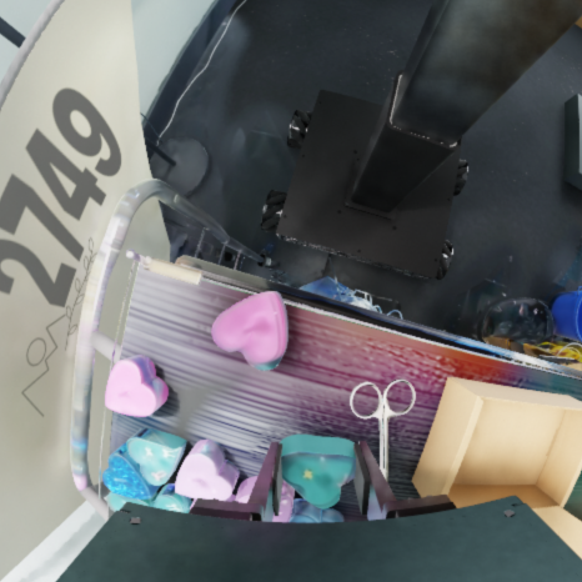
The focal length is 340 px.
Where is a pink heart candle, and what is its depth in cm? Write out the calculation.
Pixel: (245, 330)
Opposite edges: (241, 352), (276, 291)
Apparent span = sqrt((276 - 241)^2 + (352 - 291)^2) = 70 px
Physical span: about 4.2 cm
Distance from the camera = focal length * physical span / apparent span = 340 * 4.2 / 70 = 20.4 cm
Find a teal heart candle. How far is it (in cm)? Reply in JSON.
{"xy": [312, 477], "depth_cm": 16.7}
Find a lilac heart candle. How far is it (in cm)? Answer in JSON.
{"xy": [216, 480], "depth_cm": 18.9}
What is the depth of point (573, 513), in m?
0.211
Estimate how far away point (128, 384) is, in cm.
19.1
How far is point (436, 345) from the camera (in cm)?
21.3
